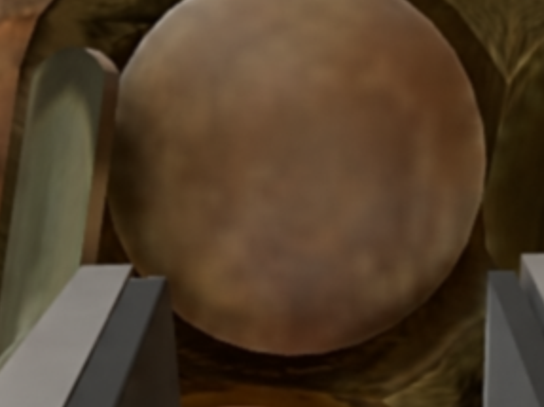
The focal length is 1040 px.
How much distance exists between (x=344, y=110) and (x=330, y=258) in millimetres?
14

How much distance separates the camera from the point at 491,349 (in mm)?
77

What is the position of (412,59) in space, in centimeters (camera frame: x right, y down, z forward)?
(1.3, -1.3, 9.7)

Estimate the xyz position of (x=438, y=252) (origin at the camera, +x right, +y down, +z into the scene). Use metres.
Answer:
(0.017, 0.005, 0.103)

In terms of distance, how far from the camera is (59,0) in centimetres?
12.2

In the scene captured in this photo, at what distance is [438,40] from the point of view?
0.104 metres

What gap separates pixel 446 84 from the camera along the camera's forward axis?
0.099 meters

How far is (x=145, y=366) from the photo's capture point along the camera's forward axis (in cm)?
6.9

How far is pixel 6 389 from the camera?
0.204 ft

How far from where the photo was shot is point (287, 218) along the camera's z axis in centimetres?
9.2

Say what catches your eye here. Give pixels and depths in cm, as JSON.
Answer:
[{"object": "pale egg", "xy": [251, 211], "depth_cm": 9.3}]

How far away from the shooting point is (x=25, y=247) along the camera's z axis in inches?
4.24
